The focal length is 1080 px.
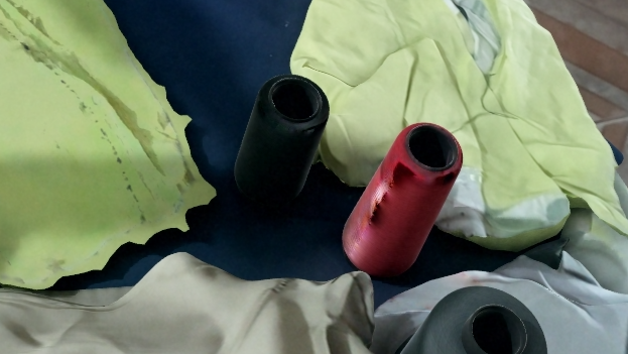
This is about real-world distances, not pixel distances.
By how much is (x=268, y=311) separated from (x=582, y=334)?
236mm

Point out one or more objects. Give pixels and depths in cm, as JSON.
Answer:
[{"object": "red thread cone", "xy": [414, 193], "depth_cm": 67.5}, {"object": "black thread cone", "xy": [273, 127], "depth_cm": 68.2}]

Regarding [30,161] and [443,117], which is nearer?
[30,161]

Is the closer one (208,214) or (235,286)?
(235,286)

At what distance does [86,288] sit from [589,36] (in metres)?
1.49

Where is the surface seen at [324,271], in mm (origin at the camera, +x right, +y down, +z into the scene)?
(7, 67, 766)

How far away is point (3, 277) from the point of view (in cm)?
69.5

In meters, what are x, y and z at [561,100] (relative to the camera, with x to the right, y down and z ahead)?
(0.207, -0.064, 0.893)

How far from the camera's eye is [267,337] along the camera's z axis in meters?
0.62

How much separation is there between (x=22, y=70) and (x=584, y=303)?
1.426ft

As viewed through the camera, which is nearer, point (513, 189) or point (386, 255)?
point (386, 255)

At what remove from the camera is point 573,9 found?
2033 mm

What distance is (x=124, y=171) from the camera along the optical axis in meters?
0.75

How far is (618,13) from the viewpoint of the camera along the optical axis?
205.6cm

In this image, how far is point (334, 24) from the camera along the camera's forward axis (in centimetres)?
86.9

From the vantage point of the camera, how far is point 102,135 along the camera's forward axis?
2.513 feet

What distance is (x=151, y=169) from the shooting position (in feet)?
2.49

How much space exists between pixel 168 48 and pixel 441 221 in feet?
0.81
